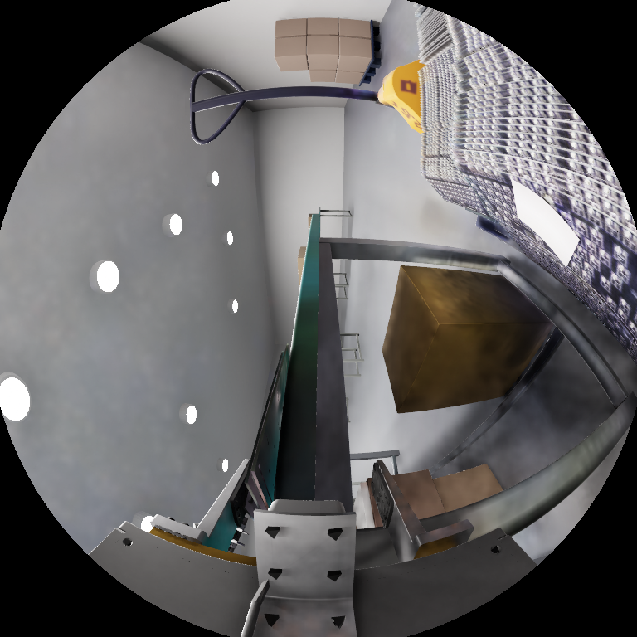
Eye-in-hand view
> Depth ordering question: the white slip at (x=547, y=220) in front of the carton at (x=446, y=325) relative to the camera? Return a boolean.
True
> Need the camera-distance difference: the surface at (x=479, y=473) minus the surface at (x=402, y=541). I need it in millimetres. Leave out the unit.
560
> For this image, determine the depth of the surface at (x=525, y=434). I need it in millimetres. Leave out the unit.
497
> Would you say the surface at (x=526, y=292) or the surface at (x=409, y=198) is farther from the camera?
surface at (x=409, y=198)
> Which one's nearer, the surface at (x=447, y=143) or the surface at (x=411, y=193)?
surface at (x=447, y=143)
